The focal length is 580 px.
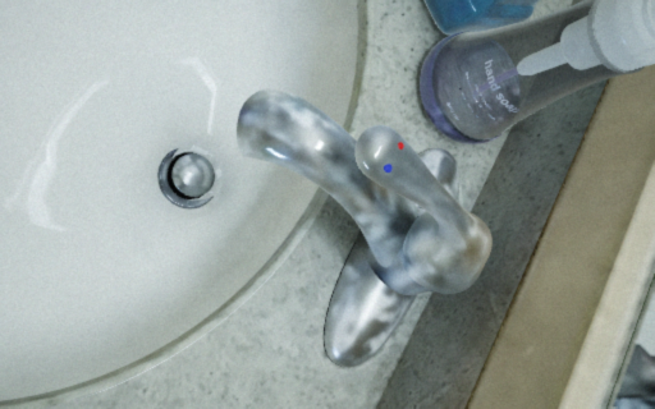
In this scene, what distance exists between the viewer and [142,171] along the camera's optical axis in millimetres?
464

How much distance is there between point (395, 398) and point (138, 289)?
21.1 cm

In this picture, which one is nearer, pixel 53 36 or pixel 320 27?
pixel 53 36

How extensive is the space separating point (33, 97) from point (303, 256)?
9.27 inches

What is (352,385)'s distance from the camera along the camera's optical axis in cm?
36.9

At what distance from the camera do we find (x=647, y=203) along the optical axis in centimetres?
29.4

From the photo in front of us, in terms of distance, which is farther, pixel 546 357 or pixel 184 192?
pixel 184 192

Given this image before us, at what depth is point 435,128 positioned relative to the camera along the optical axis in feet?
1.349

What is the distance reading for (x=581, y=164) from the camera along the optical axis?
0.349 m

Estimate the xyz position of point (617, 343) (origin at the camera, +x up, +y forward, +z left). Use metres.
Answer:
(-0.065, 0.270, -0.135)

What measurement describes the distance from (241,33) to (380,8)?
0.142 m

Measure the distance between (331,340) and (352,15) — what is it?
0.245 m

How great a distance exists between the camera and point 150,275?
1.477 feet

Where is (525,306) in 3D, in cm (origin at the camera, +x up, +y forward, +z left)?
(-5.6, 31.8, -10.9)

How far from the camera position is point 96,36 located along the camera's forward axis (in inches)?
17.43

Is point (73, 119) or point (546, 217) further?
point (73, 119)

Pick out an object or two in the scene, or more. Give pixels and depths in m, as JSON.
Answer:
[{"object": "drain stopper", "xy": [191, 180], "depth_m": 0.474}, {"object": "faucet handle", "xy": [454, 251], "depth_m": 0.283}, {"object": "clear pump bottle", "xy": [543, 70], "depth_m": 0.327}]

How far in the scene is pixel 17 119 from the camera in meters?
0.415
